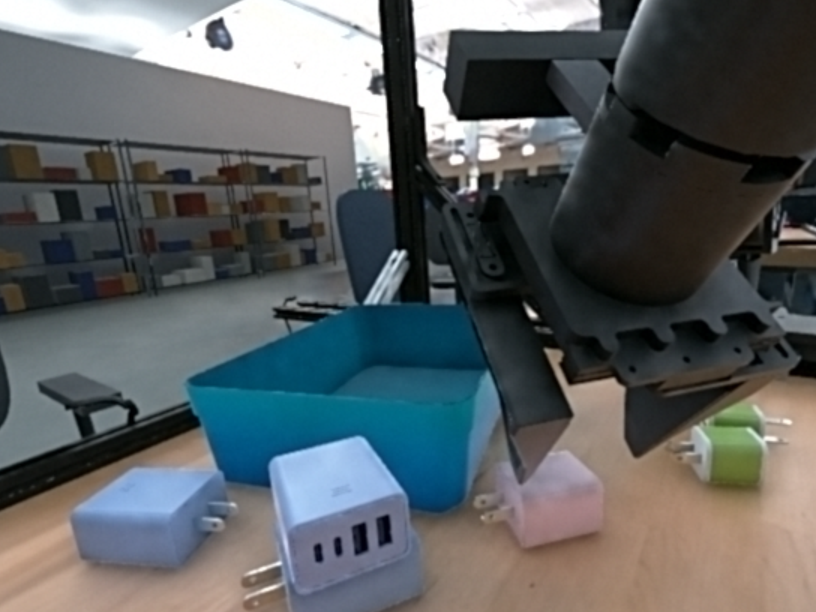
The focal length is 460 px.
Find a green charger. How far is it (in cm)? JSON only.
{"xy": [743, 462], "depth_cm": 25.6}
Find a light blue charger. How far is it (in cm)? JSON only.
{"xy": [317, 516], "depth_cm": 16.3}
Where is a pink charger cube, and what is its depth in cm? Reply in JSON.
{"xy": [543, 506], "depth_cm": 21.8}
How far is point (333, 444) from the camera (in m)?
0.215
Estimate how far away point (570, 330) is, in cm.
14.4
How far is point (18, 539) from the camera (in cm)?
25.4
